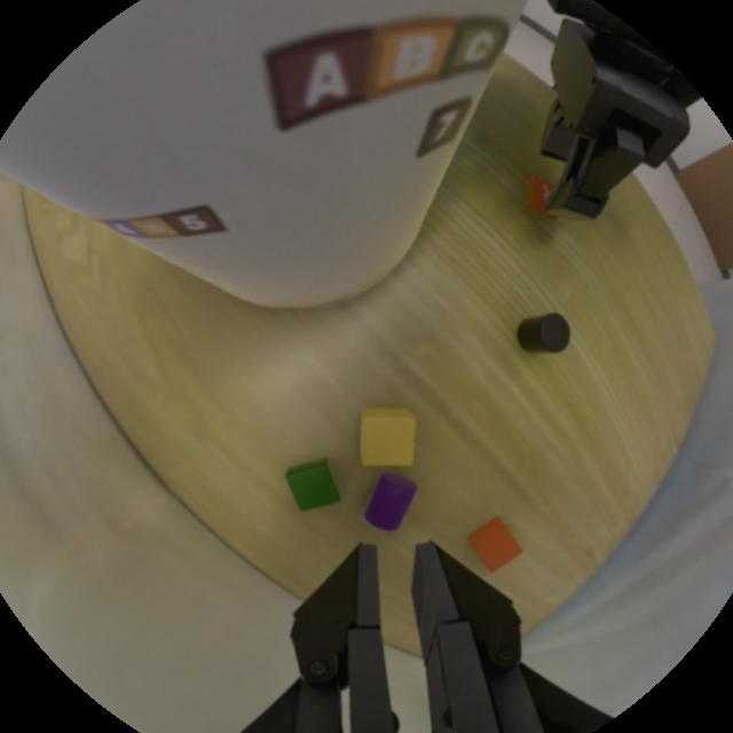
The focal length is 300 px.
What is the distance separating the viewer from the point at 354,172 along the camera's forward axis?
2.41 inches

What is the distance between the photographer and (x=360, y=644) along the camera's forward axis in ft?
0.155

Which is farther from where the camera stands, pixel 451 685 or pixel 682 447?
pixel 682 447

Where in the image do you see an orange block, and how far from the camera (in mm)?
[495,551], 190 mm

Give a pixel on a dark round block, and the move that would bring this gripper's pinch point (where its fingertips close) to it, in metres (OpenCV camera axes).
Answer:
[553, 330], offset (0.115, -0.099, 0.081)

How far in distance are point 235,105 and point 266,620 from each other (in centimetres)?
26.1

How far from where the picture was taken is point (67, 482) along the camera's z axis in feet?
0.323

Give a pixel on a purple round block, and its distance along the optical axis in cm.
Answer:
(388,501), 17.6 cm

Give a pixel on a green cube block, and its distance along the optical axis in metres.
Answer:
(313,490), 0.186 metres

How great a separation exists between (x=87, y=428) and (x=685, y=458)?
634mm

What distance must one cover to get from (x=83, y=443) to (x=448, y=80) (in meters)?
0.264

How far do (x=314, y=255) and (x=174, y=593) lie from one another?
0.660 ft

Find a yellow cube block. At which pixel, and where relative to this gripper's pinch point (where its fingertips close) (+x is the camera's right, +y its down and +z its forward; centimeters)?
(379,424), offset (-0.3, -4.1, 8.1)

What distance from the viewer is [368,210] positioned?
85mm

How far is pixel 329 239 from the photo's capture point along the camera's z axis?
95 mm

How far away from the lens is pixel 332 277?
14.0 cm

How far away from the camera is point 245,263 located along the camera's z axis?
97 millimetres

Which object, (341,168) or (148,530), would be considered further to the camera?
(148,530)

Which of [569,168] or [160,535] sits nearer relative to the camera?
[569,168]

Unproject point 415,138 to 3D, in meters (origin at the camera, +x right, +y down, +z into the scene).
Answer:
(0.012, -0.056, 0.058)

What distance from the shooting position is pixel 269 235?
7.8 centimetres

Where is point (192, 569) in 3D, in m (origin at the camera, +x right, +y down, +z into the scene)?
(-0.115, 0.135, 0.141)
